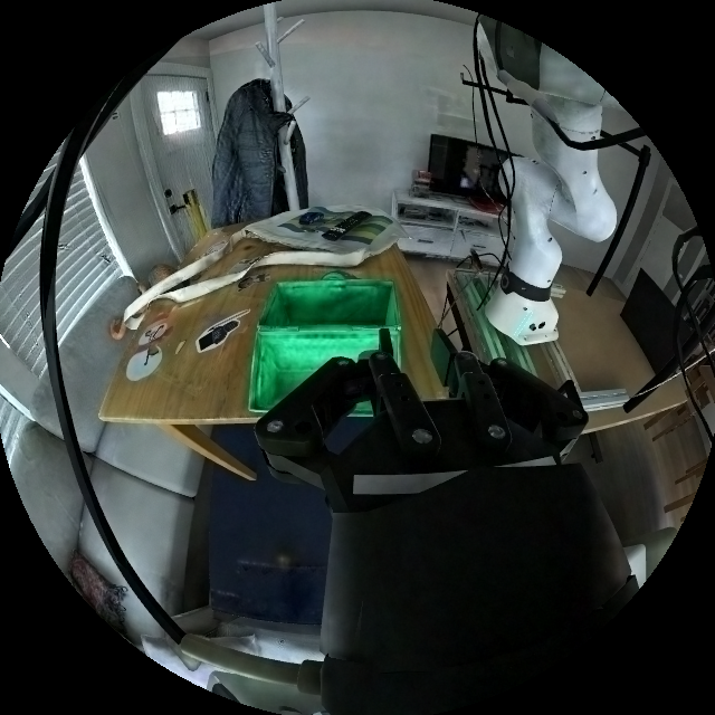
How far is the black remote control seen at <344, 230> from where the picture was taken in centimetres? Just the number.
46.5
From this vantage point, how far off is the spot at <488, 562> in centimetres? Just the number.
2.3
The spot at <201, 250> further away than the spot at <408, 453>? Write 1 for yes and 0 for no.
1
Is the camera closer to the spot at <270, 413> than to the spot at <437, 294>? Write 1 for yes and 0 for no.
1
which of the spot at <438, 419> and the spot at <244, 274> does the camera see from farther away
spot at <244, 274>
Say how far the black remote control seen at <344, 230> is from the spot at <488, 562>. [centimetres] Just the number.
52.8
